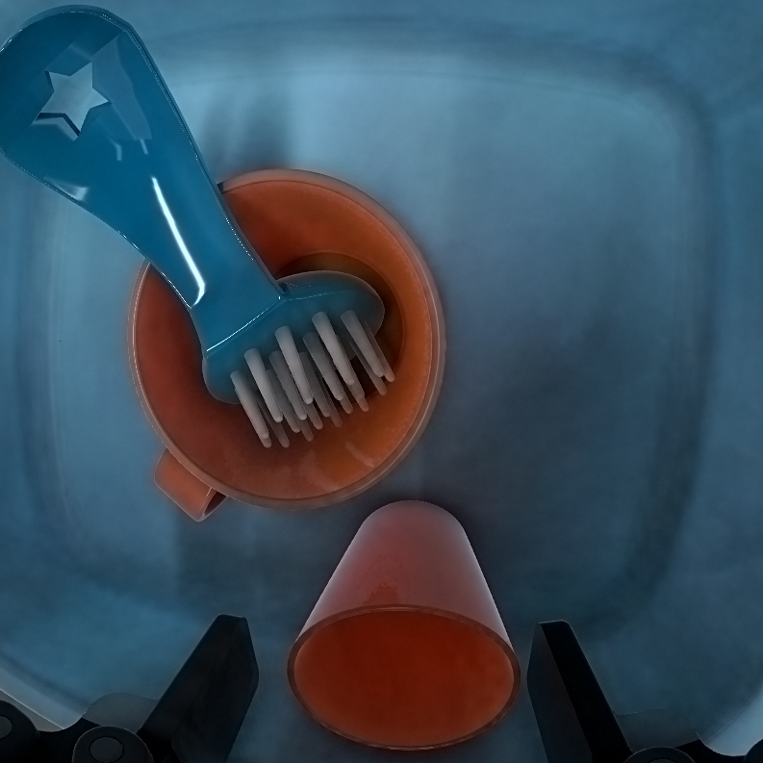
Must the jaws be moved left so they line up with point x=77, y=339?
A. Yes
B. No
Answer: A.
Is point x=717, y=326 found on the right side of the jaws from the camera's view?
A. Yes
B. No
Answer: A.
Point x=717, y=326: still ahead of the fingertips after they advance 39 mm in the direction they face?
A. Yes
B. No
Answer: B.
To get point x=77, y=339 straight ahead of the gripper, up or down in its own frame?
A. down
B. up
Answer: B.
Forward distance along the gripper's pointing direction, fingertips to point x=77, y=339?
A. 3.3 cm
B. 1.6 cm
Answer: A.
